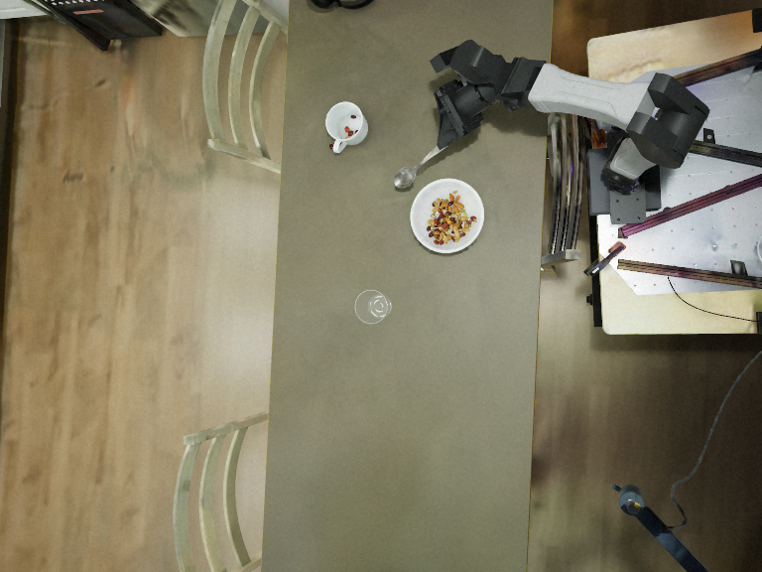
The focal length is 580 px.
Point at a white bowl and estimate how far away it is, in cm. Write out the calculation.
Pixel: (424, 212)
Edge pixels: (447, 178), (447, 253)
Size in pixels = 253 − 178 = 75 px
Physical size ≈ 16.4 cm
Distance from the camera = focal length × physical size ÷ size in pixels = 580 × 16.4 ÷ 75 = 126.8 cm
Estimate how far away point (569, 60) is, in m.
2.153
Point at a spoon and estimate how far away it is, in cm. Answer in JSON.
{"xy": [407, 177], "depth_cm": 128.0}
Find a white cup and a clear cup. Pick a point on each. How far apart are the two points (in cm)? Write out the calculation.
White cup: at (341, 117), depth ≈ 139.1 cm
Clear cup: at (375, 304), depth ≈ 136.9 cm
Offset across the image ≈ 45.7 cm
Depth offset = 139.1 − 136.9 = 2.2 cm
Distance = √(offset across the image² + depth offset²) = √(45.7² + 2.2²) = 45.8 cm
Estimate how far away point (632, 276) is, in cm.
128.8
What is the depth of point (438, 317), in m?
1.342
